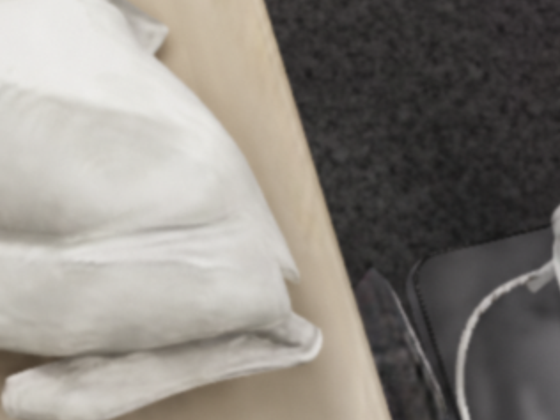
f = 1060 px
Given the spot at pixel (365, 108) and the spot at pixel (45, 257), the farther one from the lens is the spot at pixel (365, 108).
Measured from the camera, the spot at pixel (339, 116) sits behind the spot at pixel (144, 9) by 93.0 cm.
Along the camera's viewing axis, the spot at pixel (530, 185) is 139.5 cm out.
The camera is separated from the spot at pixel (183, 215) by 36.7 cm.
